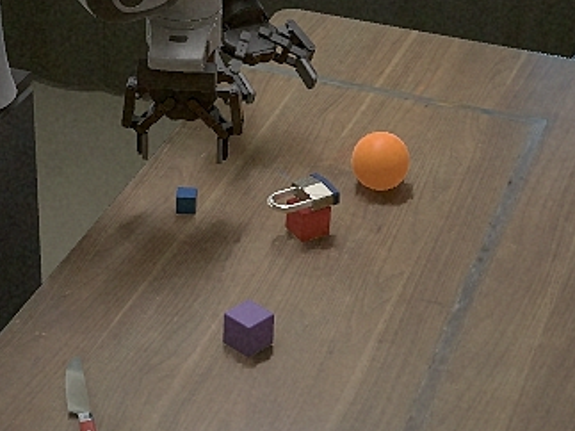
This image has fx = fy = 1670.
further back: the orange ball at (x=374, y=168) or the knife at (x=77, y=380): the orange ball
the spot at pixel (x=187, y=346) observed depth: 1.85 m
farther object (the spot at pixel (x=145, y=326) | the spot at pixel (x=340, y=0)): the spot at pixel (x=340, y=0)
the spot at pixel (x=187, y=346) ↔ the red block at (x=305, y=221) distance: 0.26 m
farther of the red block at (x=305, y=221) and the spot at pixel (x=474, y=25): the spot at pixel (x=474, y=25)
